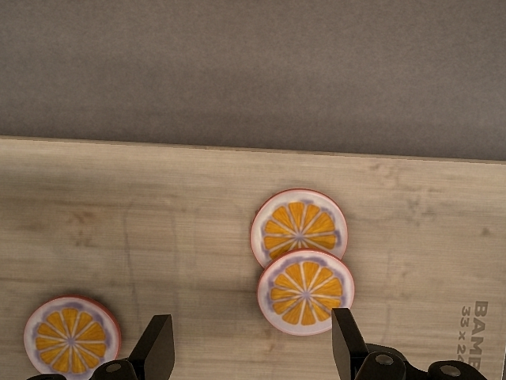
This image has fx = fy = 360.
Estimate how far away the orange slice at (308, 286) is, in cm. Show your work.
Physical size ≈ 5.5 cm
Edge pixels: (272, 325), (337, 257)
Size in the image = √((337 − 272)² + (325 − 257)²) = 94 px
Distance from the camera = focal length × physical size ÷ size in the image = 360 × 5.5 ÷ 94 = 21.1 cm
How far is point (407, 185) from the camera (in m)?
0.207
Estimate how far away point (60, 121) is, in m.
0.219
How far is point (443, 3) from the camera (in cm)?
21.3
